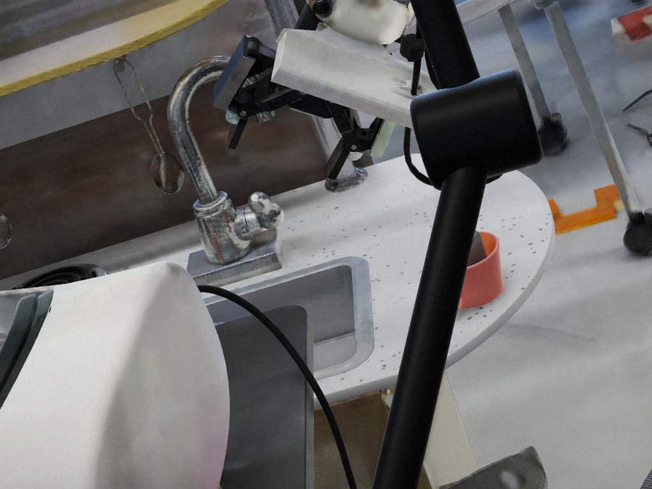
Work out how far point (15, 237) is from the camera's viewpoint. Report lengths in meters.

~1.41 meters

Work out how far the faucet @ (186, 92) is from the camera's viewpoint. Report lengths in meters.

~1.19 meters

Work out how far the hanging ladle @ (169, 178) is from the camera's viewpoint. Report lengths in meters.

~1.31 meters

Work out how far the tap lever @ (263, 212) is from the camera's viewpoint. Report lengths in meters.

~1.20 meters

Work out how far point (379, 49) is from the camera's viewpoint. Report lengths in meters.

~1.03 meters

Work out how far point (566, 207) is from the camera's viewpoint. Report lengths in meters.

~2.33 meters

